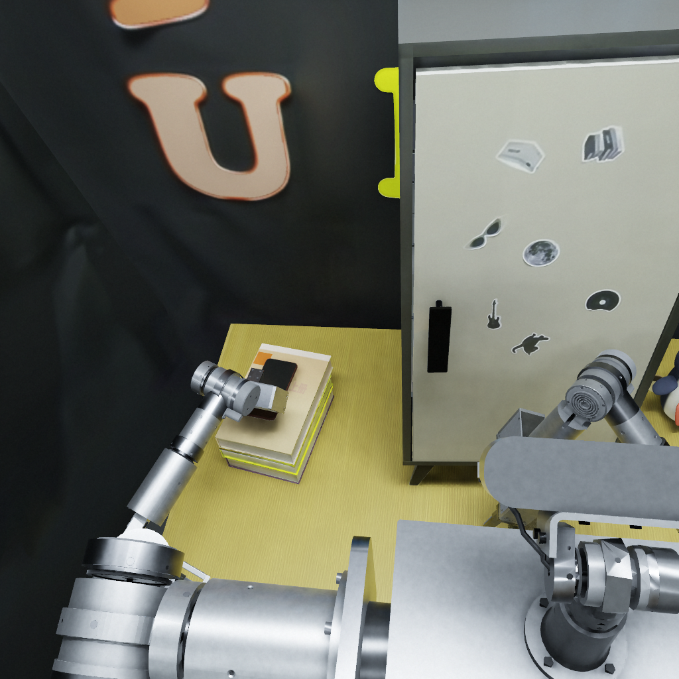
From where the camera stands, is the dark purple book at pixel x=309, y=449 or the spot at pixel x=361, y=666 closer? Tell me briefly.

Should be the spot at pixel x=361, y=666.

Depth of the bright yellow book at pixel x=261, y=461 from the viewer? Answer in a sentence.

It's 1396 millimetres away.

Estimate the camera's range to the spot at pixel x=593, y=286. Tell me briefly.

Maybe 913 millimetres.

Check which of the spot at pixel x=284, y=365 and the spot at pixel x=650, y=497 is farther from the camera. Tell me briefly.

Probably the spot at pixel x=284, y=365.

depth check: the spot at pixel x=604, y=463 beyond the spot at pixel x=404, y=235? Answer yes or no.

No.

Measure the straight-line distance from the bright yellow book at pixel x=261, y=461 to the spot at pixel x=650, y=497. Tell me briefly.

Straight line: 1081 millimetres.

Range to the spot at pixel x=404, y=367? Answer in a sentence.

It's 1066 millimetres away.

